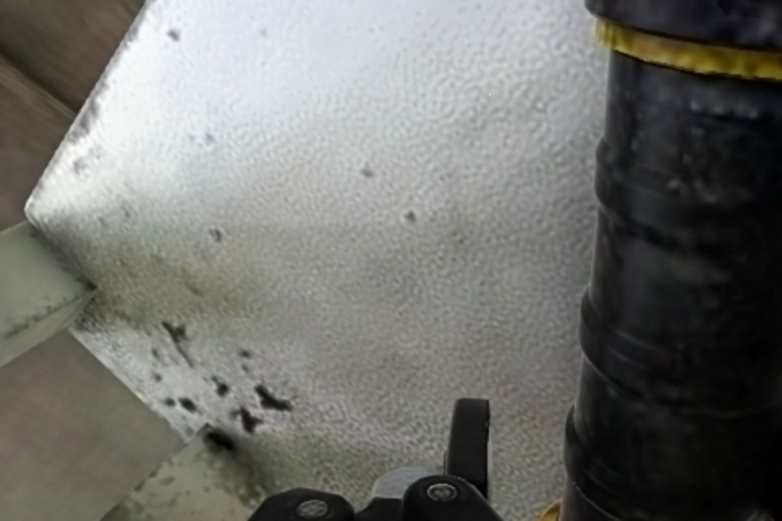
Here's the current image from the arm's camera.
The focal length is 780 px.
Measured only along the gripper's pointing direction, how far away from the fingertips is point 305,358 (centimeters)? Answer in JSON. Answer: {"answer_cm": 7.1}
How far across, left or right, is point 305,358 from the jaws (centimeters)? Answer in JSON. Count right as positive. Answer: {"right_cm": -8.5}
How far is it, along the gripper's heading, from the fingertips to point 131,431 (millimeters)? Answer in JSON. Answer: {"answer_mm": 163}
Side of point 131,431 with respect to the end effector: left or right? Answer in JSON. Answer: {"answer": "left"}
